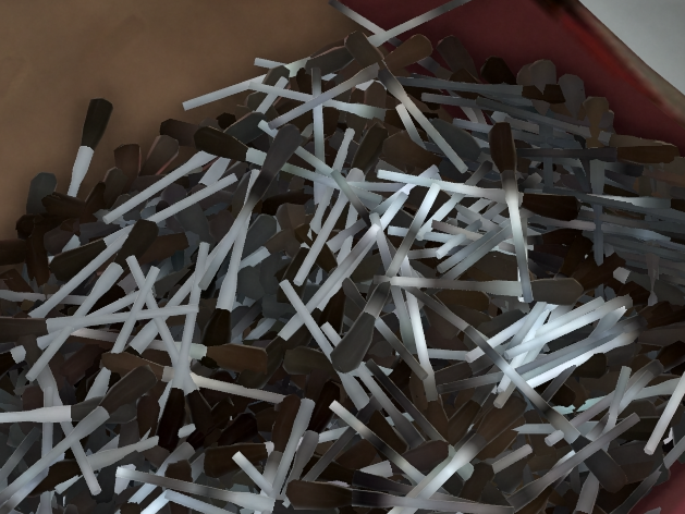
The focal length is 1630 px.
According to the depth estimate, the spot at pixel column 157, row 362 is 44 centimetres from the camera.
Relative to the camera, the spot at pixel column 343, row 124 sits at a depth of 48 centimetres.
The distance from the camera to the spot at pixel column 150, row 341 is 44 centimetres.
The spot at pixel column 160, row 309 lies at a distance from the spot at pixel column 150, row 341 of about 1 centimetre.
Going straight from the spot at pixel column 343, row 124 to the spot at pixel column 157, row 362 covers 9 centimetres.
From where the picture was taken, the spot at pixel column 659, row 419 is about 43 centimetres away.
